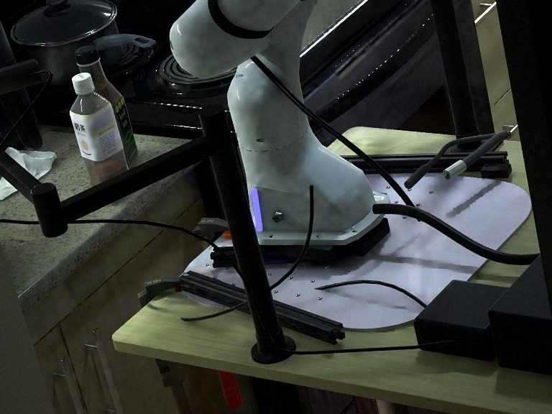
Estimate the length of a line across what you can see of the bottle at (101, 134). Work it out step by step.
Physical span ≈ 6.8 cm
Endpoints: (77, 141), (118, 130)
Span in pixels = √((118 - 77)² + (141 - 130)²) = 42 px
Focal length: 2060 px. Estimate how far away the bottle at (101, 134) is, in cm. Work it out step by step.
Depth = focal length × physical span / span in pixels = 2060 × 6.8 / 42 = 333.5 cm
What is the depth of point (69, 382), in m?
3.255
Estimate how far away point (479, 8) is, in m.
4.262
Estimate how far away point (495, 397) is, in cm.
268.8
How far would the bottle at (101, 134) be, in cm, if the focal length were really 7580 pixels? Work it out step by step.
Depth = focal length × physical span / span in pixels = 7580 × 6.8 / 42 = 1227.2 cm
